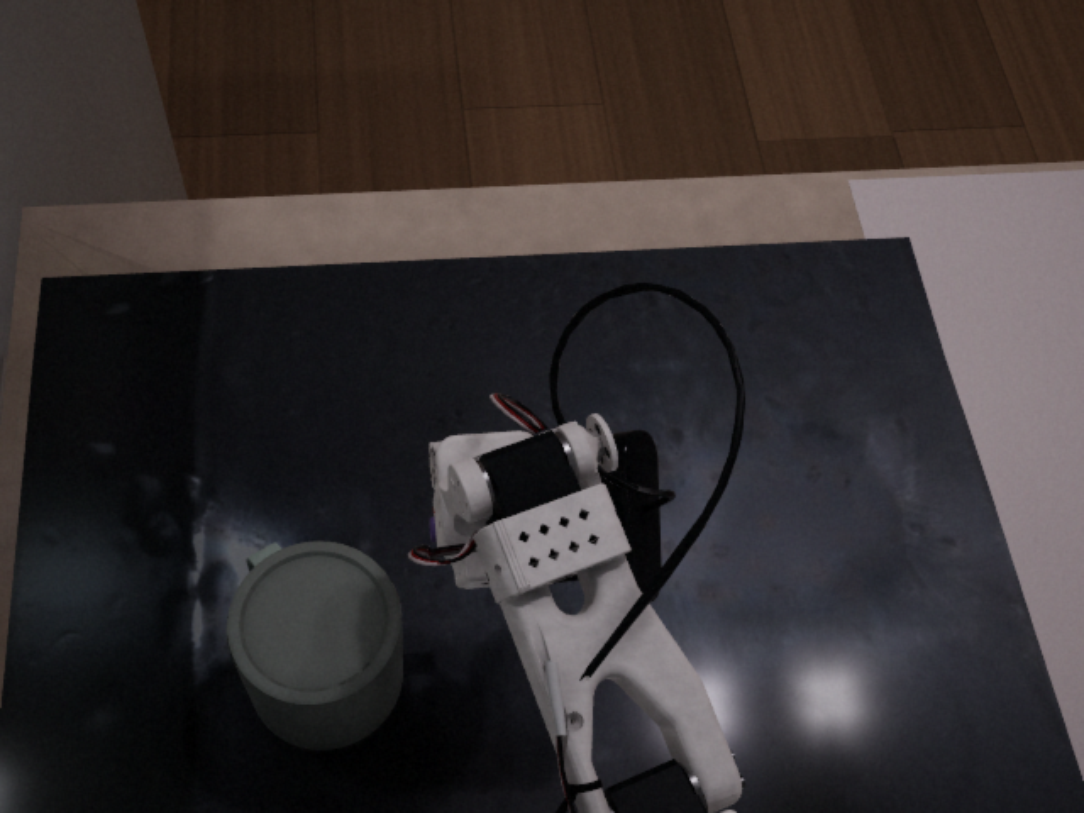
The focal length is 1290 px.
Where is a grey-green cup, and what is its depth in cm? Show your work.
Position in the image: (334, 666)
Endpoints: (229, 647), (402, 647)
Apparent size = 402 - 229 = 173 px
True size ≈ 8.6 cm
Distance from the camera = focal length × true size / apparent size = 1290 × 8.6 / 173 = 64.1 cm
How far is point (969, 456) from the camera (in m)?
0.838
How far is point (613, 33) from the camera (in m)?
2.024
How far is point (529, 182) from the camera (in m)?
1.865
